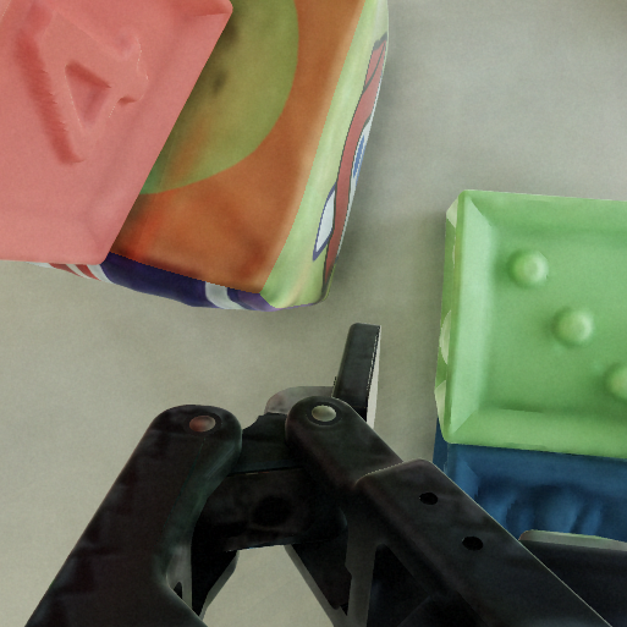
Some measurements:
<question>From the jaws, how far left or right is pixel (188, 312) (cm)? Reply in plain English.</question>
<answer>My estimate is 9.9 centimetres to the left.</answer>
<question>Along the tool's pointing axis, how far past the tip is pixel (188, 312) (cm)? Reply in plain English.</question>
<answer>3.3 centimetres in the pointing direction.</answer>
